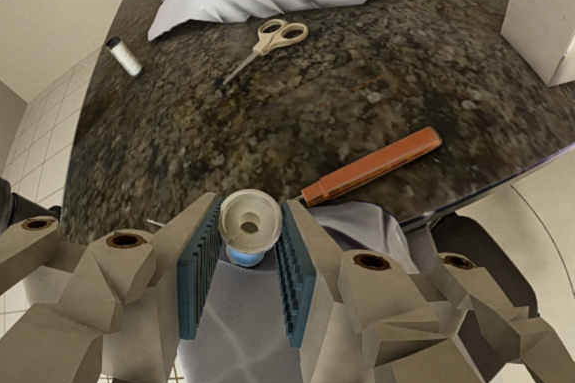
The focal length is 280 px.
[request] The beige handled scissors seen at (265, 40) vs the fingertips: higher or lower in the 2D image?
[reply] Higher.
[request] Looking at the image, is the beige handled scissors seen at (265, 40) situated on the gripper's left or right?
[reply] Right.
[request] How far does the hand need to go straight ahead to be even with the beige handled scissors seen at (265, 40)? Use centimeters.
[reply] About 18.0 cm.
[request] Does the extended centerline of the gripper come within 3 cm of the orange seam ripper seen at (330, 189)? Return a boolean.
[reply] False
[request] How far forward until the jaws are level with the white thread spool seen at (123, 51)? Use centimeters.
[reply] About 20.8 cm.
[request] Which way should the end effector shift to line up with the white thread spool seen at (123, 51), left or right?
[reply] Left.
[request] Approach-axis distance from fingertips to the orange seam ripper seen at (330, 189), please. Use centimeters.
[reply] About 6.9 cm.
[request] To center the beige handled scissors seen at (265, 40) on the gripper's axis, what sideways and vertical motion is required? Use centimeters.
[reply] Right: 1.1 cm, up: 12.8 cm.
